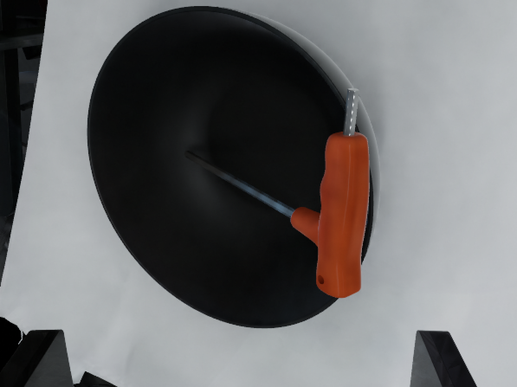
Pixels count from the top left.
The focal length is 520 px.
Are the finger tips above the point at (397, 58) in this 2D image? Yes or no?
no
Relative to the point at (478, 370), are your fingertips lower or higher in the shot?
higher
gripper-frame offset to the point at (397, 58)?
right by 0.072 meters, up by 0.048 meters, forward by 0.158 meters
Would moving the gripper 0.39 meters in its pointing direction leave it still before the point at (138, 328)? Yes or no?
no
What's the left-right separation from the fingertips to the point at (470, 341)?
right by 0.122 meters
